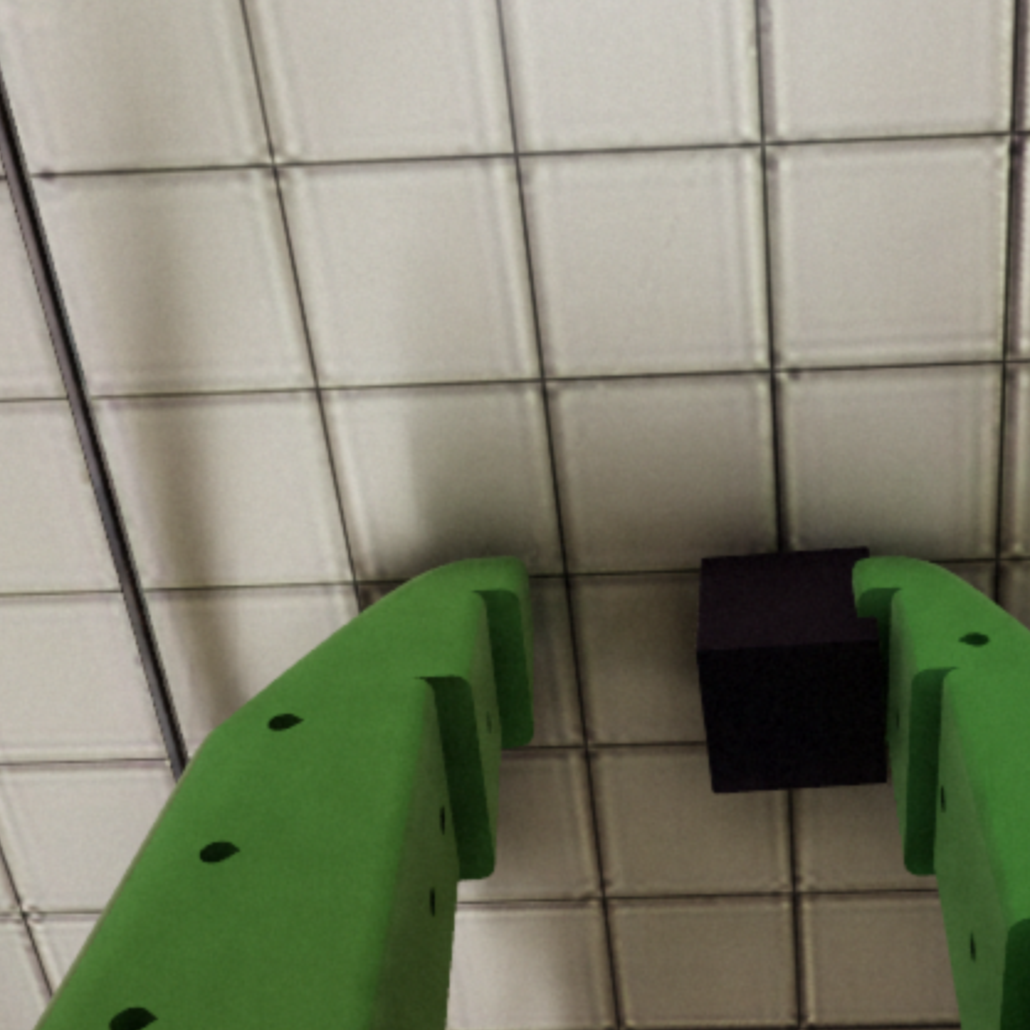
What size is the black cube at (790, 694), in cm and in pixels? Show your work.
Real size ≈ 1.5 cm
Opposite edges: (781, 553), (797, 787)
Size in pixels = √((797 − 781)² + (787 − 553)²) = 235 px
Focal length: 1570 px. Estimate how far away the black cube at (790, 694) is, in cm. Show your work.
Depth = focal length × real size ÷ size in pixels = 1570 × 1.5 ÷ 235 = 10.0 cm
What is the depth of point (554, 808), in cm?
11.1
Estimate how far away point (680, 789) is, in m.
0.110
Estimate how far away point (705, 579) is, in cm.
9.8
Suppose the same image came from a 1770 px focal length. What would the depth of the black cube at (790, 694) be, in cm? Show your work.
Depth = focal length × real size ÷ size in pixels = 1770 × 1.5 ÷ 235 = 11.3 cm
